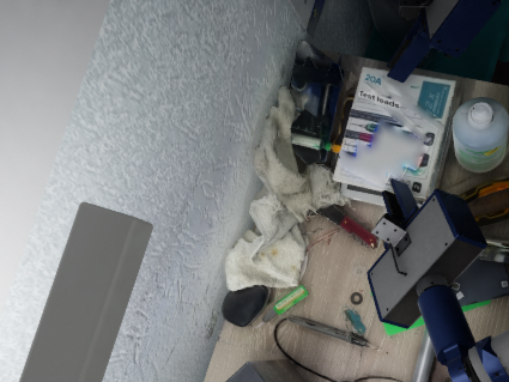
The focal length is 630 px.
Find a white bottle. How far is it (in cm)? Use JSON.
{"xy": [492, 140], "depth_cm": 79.5}
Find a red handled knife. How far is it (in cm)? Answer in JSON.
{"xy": [361, 235], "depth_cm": 93.7}
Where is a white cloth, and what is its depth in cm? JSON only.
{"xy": [282, 262], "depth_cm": 95.4}
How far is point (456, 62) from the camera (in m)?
1.29
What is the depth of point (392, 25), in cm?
118.7
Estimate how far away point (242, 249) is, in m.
0.95
